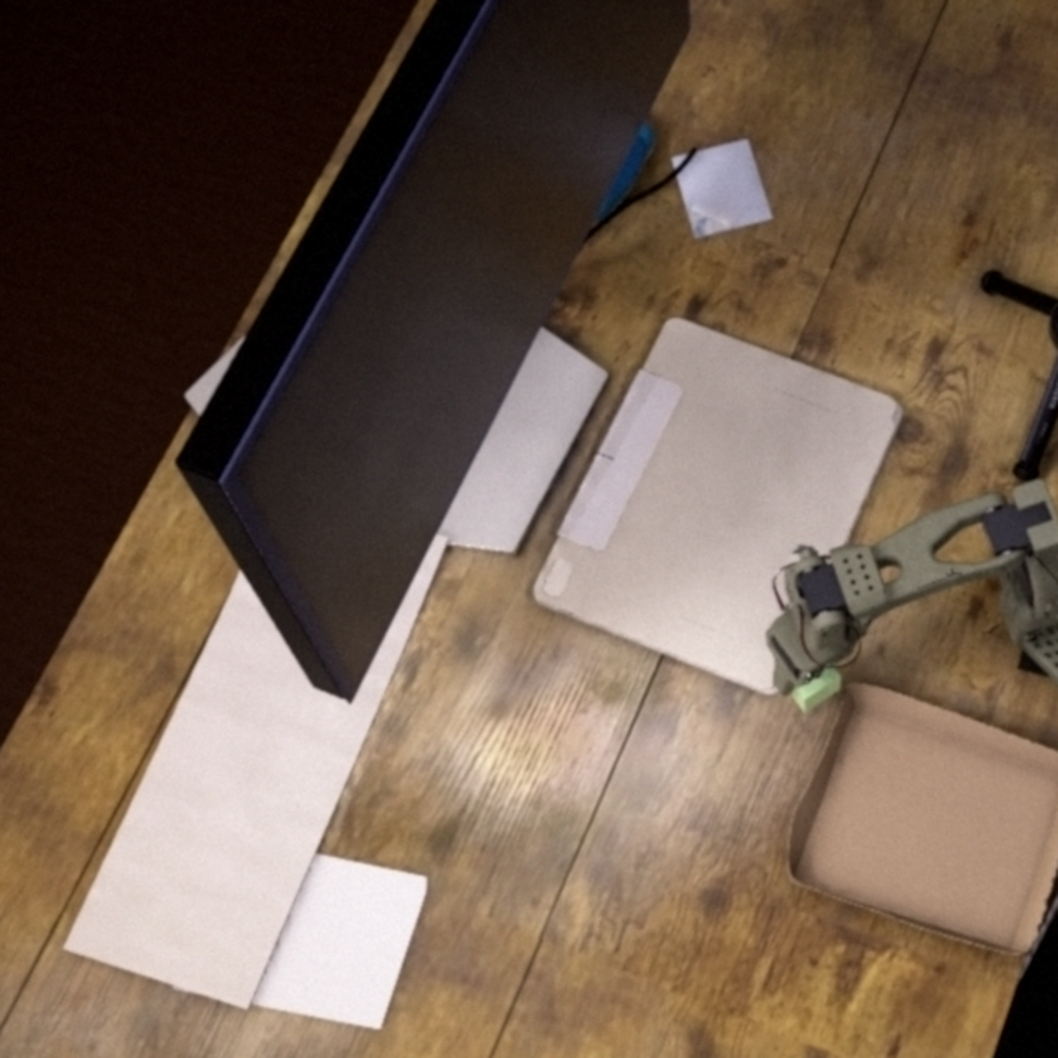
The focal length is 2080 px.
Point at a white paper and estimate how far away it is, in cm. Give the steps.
Location: (361, 955)
Edge pixels: (315, 1015), (366, 864)
Apparent size = √((366 − 315)² + (1015 − 864)²) = 159 px
True size ≈ 11.6 cm
Depth = focal length × true size / apparent size = 2080 × 11.6 / 159 = 151.7 cm
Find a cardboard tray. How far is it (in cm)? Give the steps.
Location: (955, 862)
Edge pixels: (899, 919), (969, 717)
Apparent size = √((969 − 899)² + (919 − 717)²) = 214 px
True size ≈ 16.4 cm
Depth = focal length × true size / apparent size = 2080 × 16.4 / 214 = 159.4 cm
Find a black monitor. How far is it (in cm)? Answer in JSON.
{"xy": [376, 376], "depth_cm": 129.7}
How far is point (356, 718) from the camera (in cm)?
163.6
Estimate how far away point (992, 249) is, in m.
1.822
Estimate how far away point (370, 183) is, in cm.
120.9
